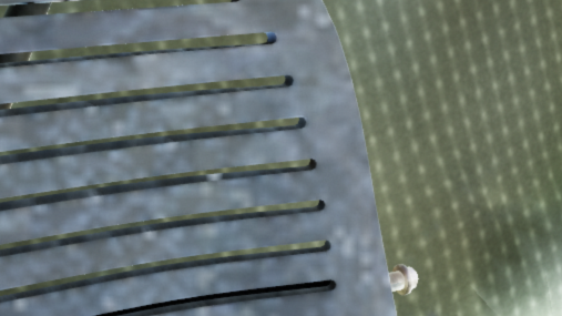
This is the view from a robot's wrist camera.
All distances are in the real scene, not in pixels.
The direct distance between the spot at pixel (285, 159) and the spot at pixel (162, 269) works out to 9.6 cm.
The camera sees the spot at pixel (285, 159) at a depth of 74.0 cm.
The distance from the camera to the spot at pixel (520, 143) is 145.8 cm.
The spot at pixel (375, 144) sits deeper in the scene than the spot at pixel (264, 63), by 62.8 cm.
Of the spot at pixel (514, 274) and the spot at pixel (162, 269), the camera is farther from the spot at pixel (514, 274).
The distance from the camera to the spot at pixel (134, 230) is 72.7 cm.
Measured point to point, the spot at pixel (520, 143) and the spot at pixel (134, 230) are 81.9 cm apart.
